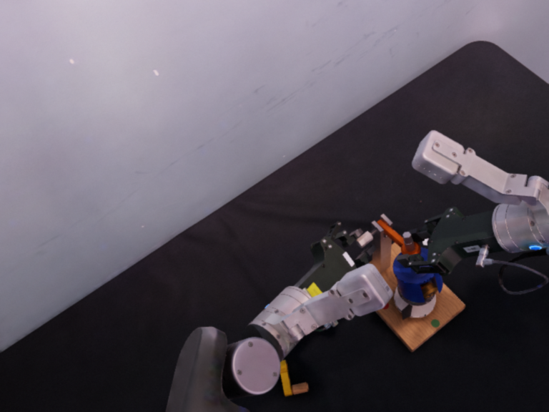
In this image, the depth of the crank near column 285, row 378 is roughly 85.0 cm.
The image puts the spot at pixel column 187, row 121 at a depth of 82.6 cm.
Going straight from the crank near column 285, row 378 to the spot at pixel column 198, row 352 covers 33.2 cm.
The segment joining the spot at pixel column 197, row 85 and the spot at pixel column 64, row 0 has a length of 23.7 cm.
The camera is separated from the spot at pixel column 64, row 0 by 58.1 cm.
